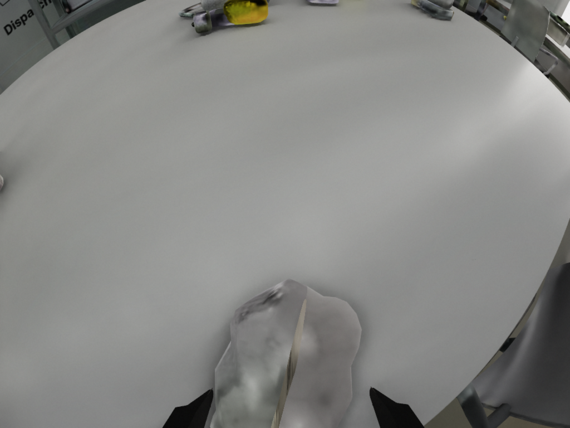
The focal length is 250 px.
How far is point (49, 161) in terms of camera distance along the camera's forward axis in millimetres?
254

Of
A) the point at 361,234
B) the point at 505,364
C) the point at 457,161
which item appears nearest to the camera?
the point at 361,234

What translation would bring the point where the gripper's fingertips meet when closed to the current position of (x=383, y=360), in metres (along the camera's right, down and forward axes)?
(0.072, -0.003, 0.018)

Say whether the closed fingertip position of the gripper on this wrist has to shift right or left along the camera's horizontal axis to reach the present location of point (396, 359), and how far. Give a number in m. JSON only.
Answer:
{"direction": "right", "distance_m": 0.083}

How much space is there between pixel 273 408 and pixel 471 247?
22.2 centimetres

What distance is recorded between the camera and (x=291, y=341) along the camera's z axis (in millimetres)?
131

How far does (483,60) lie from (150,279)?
0.734 meters

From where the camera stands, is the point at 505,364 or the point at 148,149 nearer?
the point at 148,149

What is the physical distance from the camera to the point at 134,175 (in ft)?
0.774

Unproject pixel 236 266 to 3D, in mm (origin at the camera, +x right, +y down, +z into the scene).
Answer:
(-39, 42, 197)

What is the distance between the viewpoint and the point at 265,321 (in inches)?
5.38

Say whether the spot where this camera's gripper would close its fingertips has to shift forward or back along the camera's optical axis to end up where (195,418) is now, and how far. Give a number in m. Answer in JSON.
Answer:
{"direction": "back", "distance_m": 0.048}

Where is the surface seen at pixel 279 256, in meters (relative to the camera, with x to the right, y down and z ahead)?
(-0.005, 0.034, 0.201)

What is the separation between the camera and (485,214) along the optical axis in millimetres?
215

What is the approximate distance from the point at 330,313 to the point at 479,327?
0.160m

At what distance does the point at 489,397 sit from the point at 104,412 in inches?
20.17

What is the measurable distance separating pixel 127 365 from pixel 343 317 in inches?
7.12

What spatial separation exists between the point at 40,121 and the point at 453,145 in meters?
0.681

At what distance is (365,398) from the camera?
0.494ft

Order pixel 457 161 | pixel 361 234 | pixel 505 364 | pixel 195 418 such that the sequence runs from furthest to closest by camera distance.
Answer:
1. pixel 505 364
2. pixel 457 161
3. pixel 361 234
4. pixel 195 418

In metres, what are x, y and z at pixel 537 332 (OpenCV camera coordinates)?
(0.514, 0.241, 0.289)

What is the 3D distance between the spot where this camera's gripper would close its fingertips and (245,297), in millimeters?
74

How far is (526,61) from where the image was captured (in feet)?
1.479

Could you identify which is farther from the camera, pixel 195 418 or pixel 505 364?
pixel 505 364

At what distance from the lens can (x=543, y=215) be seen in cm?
21.4

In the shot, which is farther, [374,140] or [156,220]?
[374,140]

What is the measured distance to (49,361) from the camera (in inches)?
5.76
